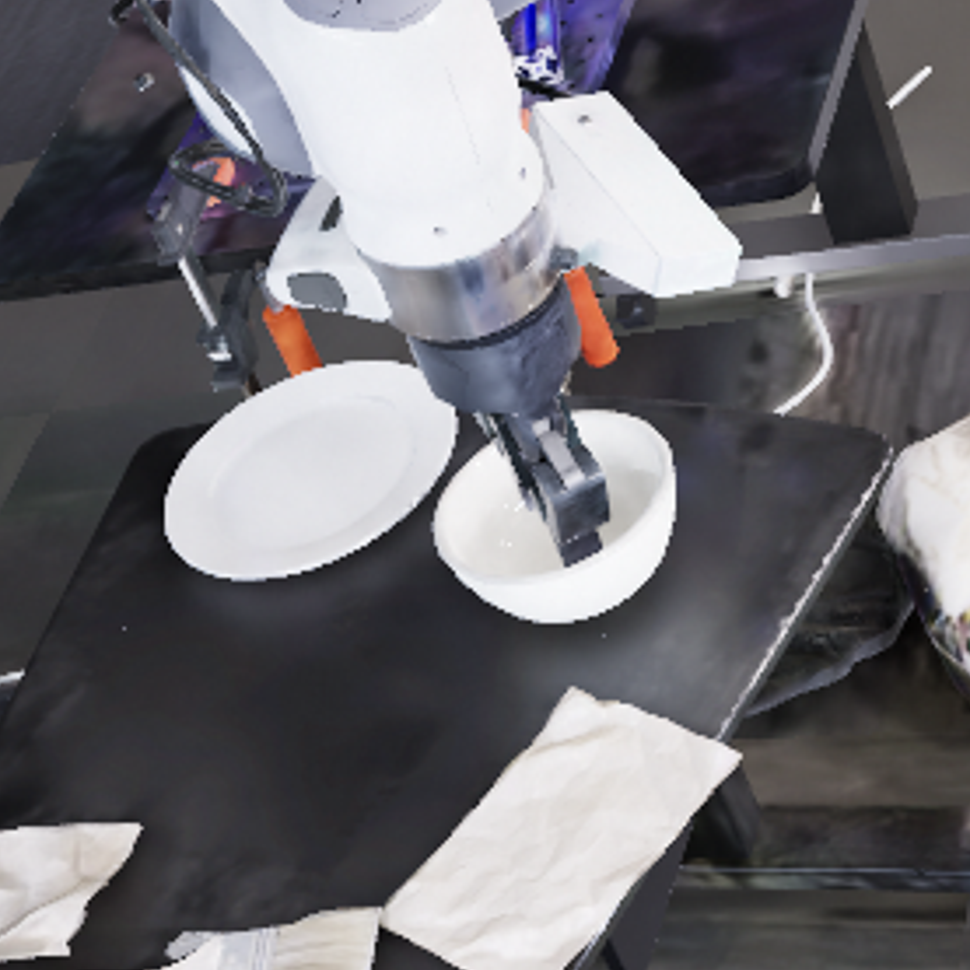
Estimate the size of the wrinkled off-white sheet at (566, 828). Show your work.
Actual span ~ 16.5 cm
Endpoints: (451, 962), (662, 717)
Span in pixels = sqrt((662 - 451)**2 + (962 - 717)**2) = 323 px
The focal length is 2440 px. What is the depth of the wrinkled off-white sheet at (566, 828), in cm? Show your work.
Distance = focal length * actual span / span in pixels = 2440 * 16.5 / 323 = 124.6 cm
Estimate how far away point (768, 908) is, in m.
2.035
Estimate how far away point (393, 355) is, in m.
2.848
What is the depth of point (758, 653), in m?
1.230
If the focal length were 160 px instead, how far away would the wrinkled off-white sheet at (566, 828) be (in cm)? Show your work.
Distance = focal length * actual span / span in pixels = 160 * 16.5 / 323 = 8.2 cm
